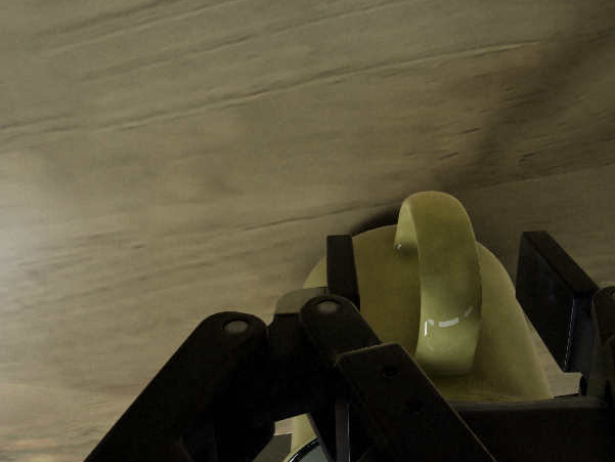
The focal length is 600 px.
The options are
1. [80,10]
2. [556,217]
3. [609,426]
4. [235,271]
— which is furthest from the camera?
[235,271]

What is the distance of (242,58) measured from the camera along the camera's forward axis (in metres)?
0.18

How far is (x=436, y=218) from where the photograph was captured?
0.523 ft

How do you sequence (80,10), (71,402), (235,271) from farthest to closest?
1. (71,402)
2. (235,271)
3. (80,10)

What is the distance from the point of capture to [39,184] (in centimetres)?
21.6

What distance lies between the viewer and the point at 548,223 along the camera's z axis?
0.735 feet

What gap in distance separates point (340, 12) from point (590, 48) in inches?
3.10

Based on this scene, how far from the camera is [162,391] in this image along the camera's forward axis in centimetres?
10.0

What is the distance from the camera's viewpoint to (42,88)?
19.2 cm

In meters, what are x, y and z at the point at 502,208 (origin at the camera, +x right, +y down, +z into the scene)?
(0.073, -0.008, 0.220)

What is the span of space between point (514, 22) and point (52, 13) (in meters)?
0.14

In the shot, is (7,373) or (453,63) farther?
(7,373)

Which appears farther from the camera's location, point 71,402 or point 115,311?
point 71,402

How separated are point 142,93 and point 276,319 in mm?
100

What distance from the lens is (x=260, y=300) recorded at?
0.829 feet

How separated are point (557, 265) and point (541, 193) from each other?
81mm

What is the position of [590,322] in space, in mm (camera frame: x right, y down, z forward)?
(61, 20, 125)

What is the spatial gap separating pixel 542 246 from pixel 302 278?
11.3 centimetres

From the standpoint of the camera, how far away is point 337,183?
21.4 cm

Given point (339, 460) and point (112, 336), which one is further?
point (112, 336)

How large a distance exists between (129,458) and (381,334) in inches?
4.07

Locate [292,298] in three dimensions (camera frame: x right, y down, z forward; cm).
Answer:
(-0.3, 1.6, 13.8)

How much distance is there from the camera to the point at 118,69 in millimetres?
188
